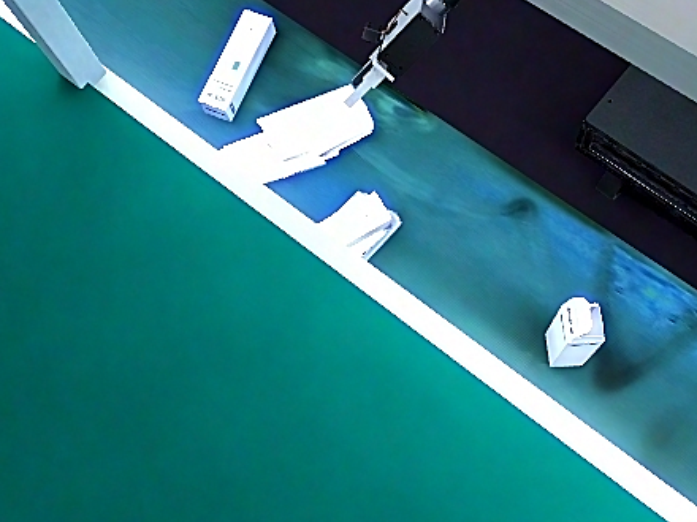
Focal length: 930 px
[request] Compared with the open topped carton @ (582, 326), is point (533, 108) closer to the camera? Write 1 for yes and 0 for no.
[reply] 0
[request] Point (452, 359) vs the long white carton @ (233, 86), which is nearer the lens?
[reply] point (452, 359)
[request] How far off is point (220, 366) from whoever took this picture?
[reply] Estimated at 0.960 meters.
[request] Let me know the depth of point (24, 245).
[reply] That's 1.016 meters.
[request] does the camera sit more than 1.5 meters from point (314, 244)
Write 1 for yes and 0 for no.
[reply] 0
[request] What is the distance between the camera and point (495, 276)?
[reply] Depth: 1.416 meters.
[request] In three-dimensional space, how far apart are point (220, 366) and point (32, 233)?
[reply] 0.268 meters or so.
